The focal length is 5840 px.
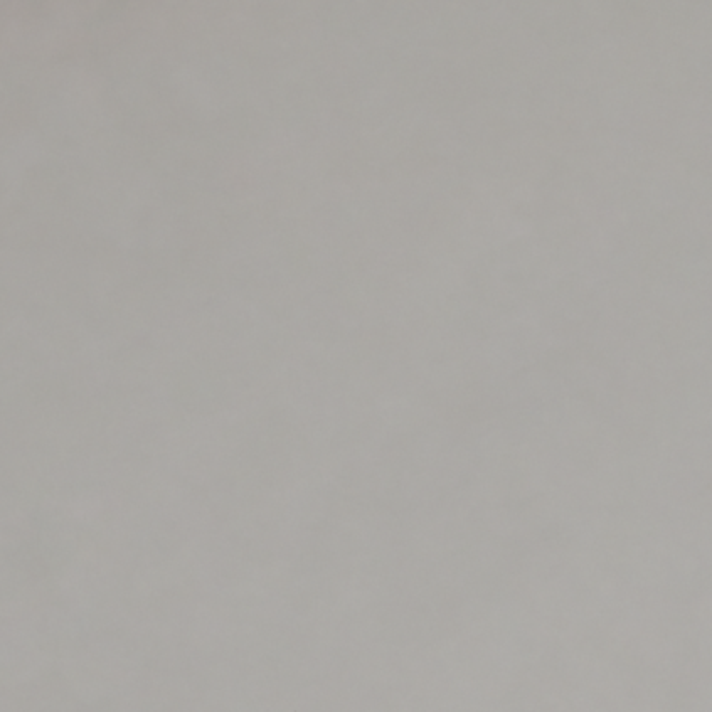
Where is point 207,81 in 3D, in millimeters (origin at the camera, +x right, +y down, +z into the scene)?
(-23, -42, 887)

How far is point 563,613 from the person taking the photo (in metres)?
0.832

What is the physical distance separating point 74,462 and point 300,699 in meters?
0.052

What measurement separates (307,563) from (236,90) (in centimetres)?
8.8

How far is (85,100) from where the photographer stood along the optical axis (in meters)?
0.883

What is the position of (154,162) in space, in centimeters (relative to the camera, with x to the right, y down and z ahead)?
(-3.0, -2.9, 87.7)

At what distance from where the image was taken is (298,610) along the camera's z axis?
0.829 metres

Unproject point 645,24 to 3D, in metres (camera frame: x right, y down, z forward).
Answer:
(0.045, -0.051, 0.898)

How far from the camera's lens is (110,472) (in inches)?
33.15

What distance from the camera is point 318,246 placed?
86.9 cm

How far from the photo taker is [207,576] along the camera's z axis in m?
0.832

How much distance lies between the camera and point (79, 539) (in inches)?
32.86

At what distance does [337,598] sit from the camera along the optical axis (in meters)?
0.831

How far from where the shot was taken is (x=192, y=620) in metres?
0.827

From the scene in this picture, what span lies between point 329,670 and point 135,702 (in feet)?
0.091
